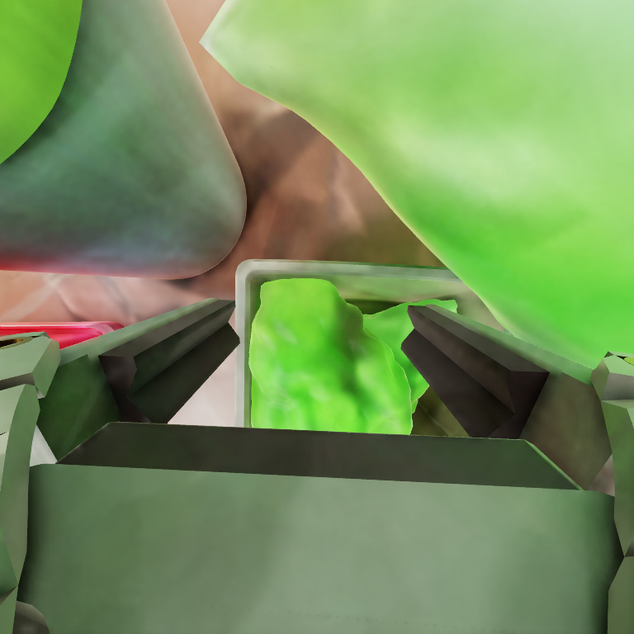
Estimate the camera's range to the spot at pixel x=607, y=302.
I'd estimate 6.6 cm.
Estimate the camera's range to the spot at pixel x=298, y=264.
I'd estimate 12.8 cm.
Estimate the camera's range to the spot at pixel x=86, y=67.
I'd estimate 6.9 cm.
